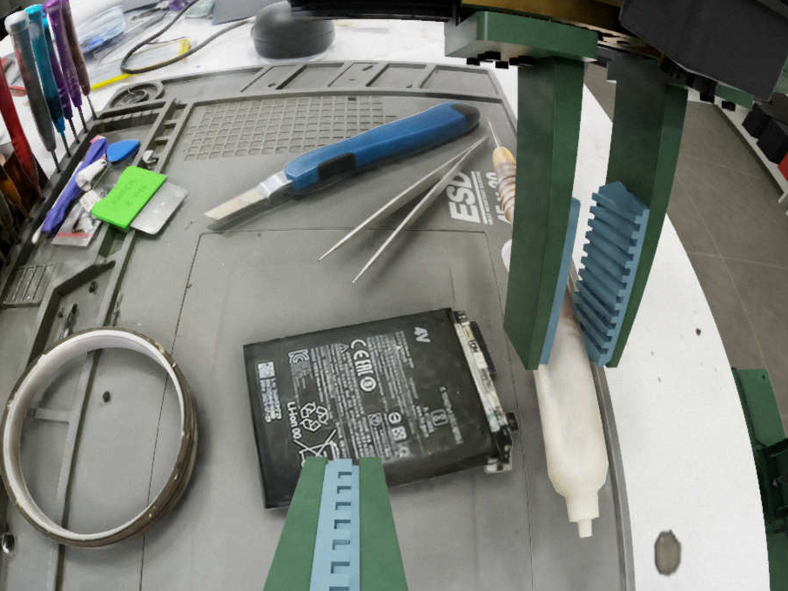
Distance from the fingertips to the pale syringe seen at (570, 466): 0.066 m.
The left/right gap between the gripper fingers and the blue utility knife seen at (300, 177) measures 0.025 m left.
To be in line with the black phone battery seen at (306, 386), the fingertips should slide 0.016 m left.
